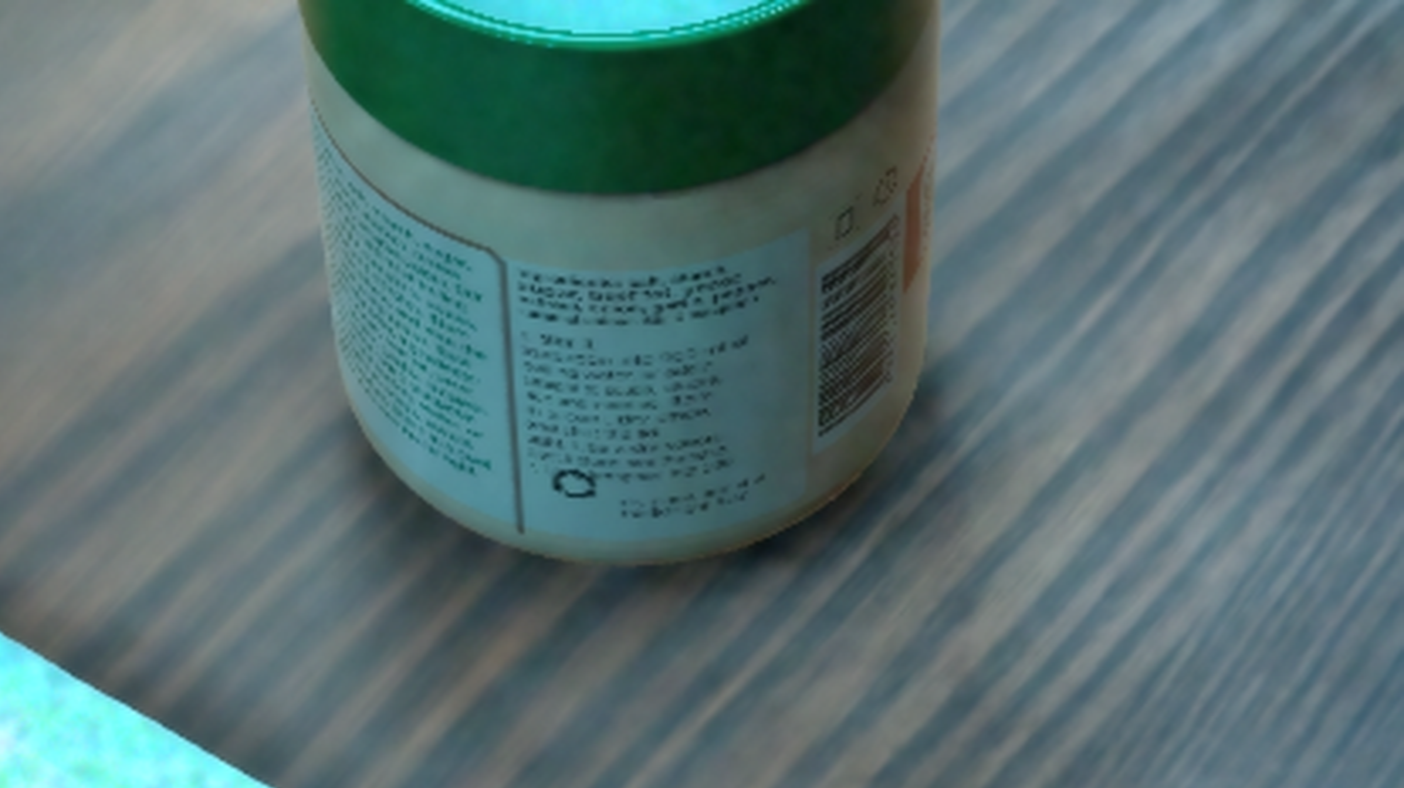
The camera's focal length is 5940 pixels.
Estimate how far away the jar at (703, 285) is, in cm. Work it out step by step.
Physical span ≈ 6.4 cm
Edges: (331, 297), (930, 278)
Span in the image = √((930 − 331)² + (297 − 278)²) = 599 px
Depth = focal length × physical span ÷ span in the image = 5940 × 6.4 ÷ 599 = 63.5 cm
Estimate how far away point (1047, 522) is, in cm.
65.0
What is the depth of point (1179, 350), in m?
0.665
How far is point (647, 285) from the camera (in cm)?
60.5
